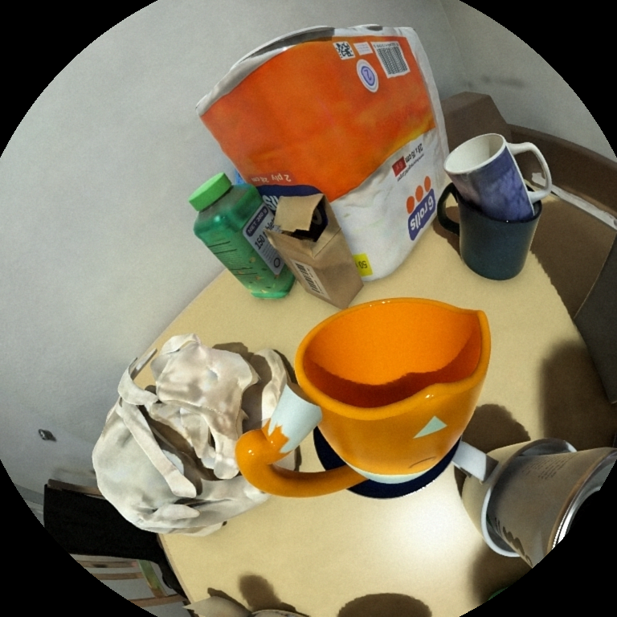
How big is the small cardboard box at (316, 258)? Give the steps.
Physical size ~ 14.9 cm
Edges: (287, 196), (340, 309)
Size in the image = sqrt((340 - 287)**2 + (309 - 196)**2) = 125 px
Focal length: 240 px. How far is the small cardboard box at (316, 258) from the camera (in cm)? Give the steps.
Distance from the camera = focal length * physical size / size in the image = 240 * 14.9 / 125 = 28.6 cm
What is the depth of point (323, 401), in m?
0.07
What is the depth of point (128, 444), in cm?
15.4
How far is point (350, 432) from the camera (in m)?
0.07
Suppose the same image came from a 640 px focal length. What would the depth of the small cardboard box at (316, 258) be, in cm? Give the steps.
Distance from the camera = focal length * physical size / size in the image = 640 * 14.9 / 125 = 76.3 cm
